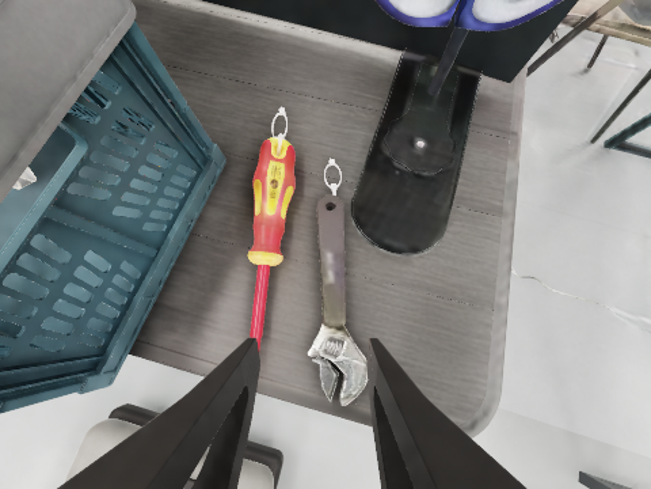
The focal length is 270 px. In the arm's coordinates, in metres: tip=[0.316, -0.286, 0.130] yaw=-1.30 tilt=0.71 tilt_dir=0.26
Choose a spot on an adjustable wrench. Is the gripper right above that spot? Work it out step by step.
Adjustable wrench: pixel (332, 329)
Spot straight below the gripper: (319, 332)
Offset right in the image ≈ 0.010 m
Offset up in the image ≈ 0.001 m
Image right, in the arm's axes = (cos(yaw), sin(yaw)) = (cos(-1.30), sin(-1.30)) = (0.267, -0.964)
Image up, in the arm's axes = (-sin(yaw), cos(yaw)) = (0.964, 0.267)
Move = offset right * image right + offset up * image up = 0.010 * (0.267, -0.964) + 0.001 * (0.964, 0.267) = (0.004, -0.009) m
New position = tip + move = (0.316, -0.286) + (0.004, -0.009) = (0.320, -0.295) m
Distance to move = sqrt(0.004^2 + (-0.009)^2) = 0.010 m
Lined up (within 0.02 m)? 0.010 < 0.02, so yes
